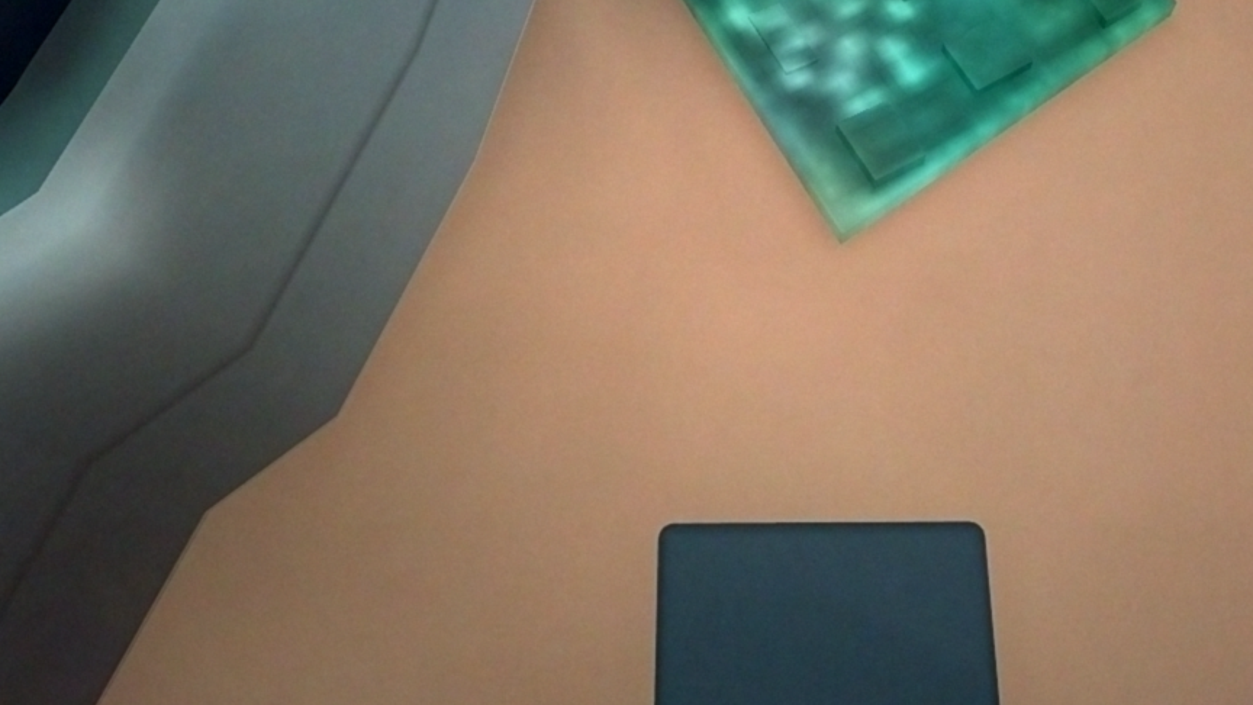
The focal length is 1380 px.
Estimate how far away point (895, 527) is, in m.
0.08
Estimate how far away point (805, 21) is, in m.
0.14
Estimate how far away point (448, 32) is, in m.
0.12
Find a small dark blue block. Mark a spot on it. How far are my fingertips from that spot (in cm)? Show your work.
Where the fingertips would meet: at (823, 701), depth ≈ 8.4 cm
Small dark blue block: at (792, 668), depth ≈ 8.0 cm
Forward = object depth − fingertip depth = 8.0 − 8.4 = -0.4 cm
Right of the fingertips ≈ -0.2 cm
Down from the fingertips ≈ -0.3 cm
Straight-line distance = √(forward² + right² + down²) = √((-0.4)² + (-0.2)² + (-0.3)²) = 0.5 cm
